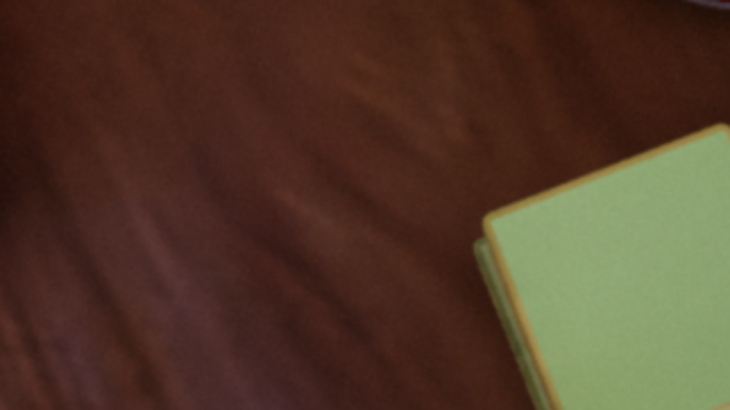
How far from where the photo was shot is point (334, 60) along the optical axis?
0.613 ft

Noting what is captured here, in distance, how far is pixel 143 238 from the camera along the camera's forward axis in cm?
18.7

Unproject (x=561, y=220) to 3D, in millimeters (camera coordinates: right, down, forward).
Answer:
(21, 2, 119)

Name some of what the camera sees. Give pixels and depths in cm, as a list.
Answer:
- yellow block (712, 320): 11.4 cm

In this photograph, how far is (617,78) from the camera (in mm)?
179

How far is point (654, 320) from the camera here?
0.115 m

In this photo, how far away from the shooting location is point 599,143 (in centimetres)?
17.8

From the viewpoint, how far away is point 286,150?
7.30 inches

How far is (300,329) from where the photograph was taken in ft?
0.590

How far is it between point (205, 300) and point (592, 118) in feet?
0.229

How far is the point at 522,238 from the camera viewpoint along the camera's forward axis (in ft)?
0.390

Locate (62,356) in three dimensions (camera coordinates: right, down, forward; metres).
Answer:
(-0.049, 0.025, 0.185)

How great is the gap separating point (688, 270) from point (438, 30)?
0.267 ft

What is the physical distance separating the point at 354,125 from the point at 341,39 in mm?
15
